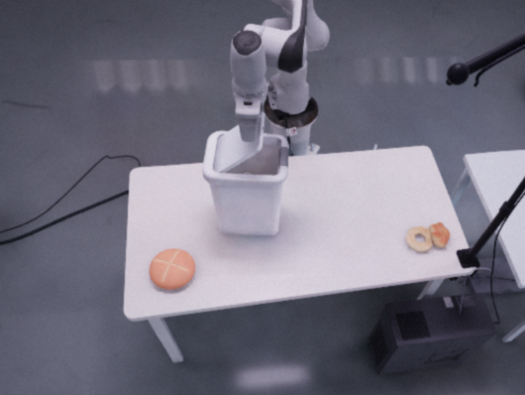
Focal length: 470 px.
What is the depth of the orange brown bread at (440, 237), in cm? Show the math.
Real size ≈ 9.9 cm
Opposite edges: (437, 222), (442, 248)
Apparent size = √((442 - 437)² + (248 - 222)²) = 26 px
Distance from the camera = focal length × real size / apparent size = 470 × 9.9 / 26 = 179.0 cm
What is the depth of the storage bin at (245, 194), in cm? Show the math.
Real size ≈ 25.1 cm
Opposite edges: (202, 171), (287, 174)
Apparent size = √((287 - 202)² + (174 - 171)²) = 85 px
Distance from the camera = focal length × real size / apparent size = 470 × 25.1 / 85 = 138.8 cm
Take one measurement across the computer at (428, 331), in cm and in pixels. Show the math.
Real size ≈ 56.5 cm
Opposite edges: (369, 340), (493, 323)
Apparent size = √((493 - 369)² + (340 - 323)²) = 125 px
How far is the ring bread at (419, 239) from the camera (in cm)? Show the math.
Real size ≈ 9.4 cm
Opposite edges: (405, 239), (430, 239)
Apparent size = 430 - 405 = 25 px
Distance from the camera = focal length × real size / apparent size = 470 × 9.4 / 25 = 176.7 cm
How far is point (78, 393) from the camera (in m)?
2.069
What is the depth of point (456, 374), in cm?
225.4
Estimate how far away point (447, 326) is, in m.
1.930
